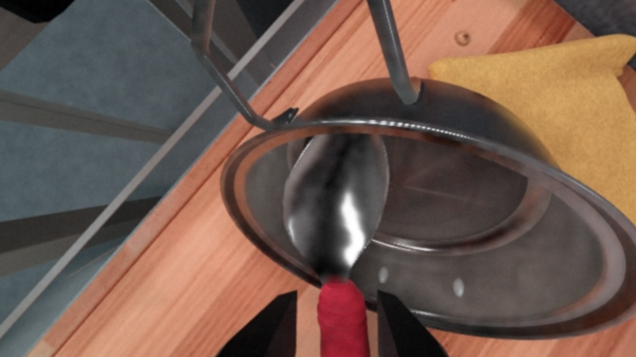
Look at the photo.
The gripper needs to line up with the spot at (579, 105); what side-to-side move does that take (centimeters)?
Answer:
right: 12.2 cm
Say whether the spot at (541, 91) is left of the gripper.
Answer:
nope
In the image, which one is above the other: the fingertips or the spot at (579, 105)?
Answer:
the spot at (579, 105)
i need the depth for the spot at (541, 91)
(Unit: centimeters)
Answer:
roughly 11.8 cm
